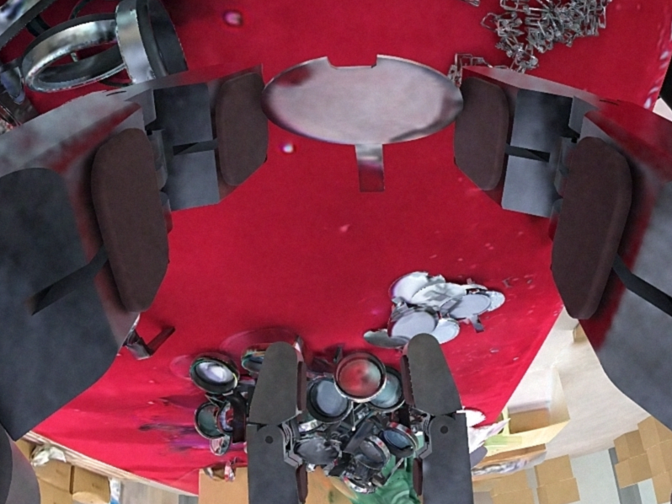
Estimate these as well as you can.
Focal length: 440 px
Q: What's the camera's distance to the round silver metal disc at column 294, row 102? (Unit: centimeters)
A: 12.5 cm
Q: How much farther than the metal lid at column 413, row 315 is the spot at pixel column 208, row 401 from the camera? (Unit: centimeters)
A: 22.6 cm
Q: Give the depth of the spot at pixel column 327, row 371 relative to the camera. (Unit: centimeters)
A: 55.3 cm
